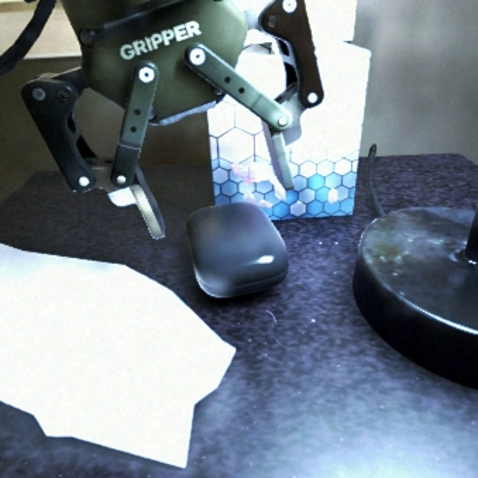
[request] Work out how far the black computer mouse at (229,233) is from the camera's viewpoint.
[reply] The depth is 24.0 centimetres.
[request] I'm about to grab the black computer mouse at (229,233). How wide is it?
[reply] Around 5.6 centimetres, I'd say.
